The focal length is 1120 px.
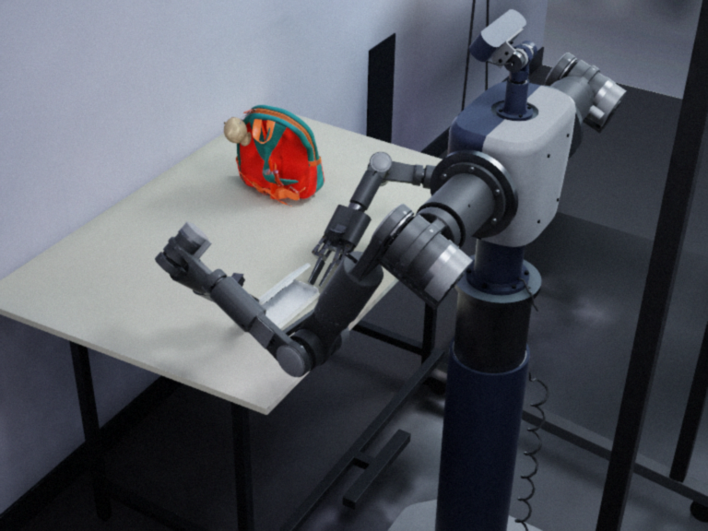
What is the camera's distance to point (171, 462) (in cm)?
328.0

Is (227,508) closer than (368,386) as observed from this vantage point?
Yes

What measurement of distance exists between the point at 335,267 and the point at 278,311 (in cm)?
17.1

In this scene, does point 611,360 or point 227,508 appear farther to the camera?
point 611,360

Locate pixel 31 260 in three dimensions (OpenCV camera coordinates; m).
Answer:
(-0.801, -0.013, 2.772)

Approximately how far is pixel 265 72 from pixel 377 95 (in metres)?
0.799

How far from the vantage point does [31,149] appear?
2658 mm

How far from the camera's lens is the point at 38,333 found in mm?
2884

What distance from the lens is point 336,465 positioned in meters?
3.086

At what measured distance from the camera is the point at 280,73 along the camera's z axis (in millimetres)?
3528

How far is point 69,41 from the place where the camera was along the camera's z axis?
2.658 meters

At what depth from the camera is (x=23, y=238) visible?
2.726m

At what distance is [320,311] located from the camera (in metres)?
2.093

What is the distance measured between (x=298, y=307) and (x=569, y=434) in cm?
107.1

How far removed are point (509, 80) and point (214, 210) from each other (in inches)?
43.85

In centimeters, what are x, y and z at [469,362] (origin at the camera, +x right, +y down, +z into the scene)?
(25.1, 21.1, 242.2)
